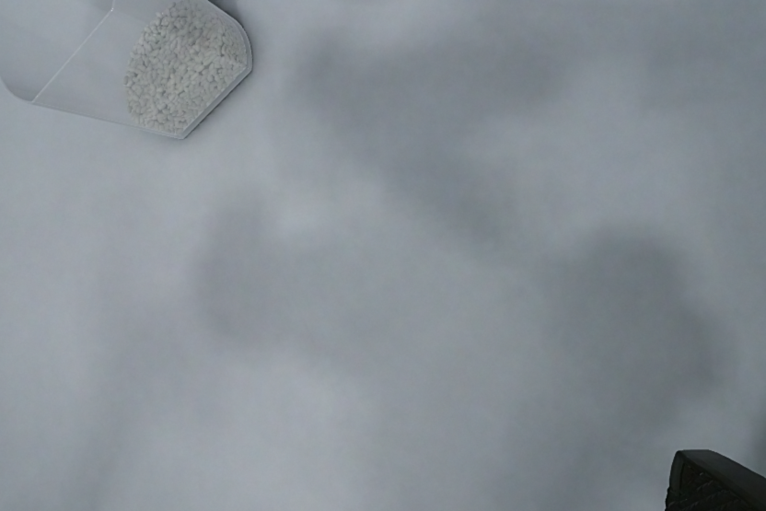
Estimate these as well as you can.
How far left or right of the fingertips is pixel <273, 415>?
19 mm to the left.

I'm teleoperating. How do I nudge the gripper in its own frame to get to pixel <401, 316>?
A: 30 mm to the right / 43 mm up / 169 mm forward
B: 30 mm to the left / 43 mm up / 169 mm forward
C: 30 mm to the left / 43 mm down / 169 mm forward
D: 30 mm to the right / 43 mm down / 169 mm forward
D

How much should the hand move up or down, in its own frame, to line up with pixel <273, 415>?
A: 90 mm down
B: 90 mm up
A

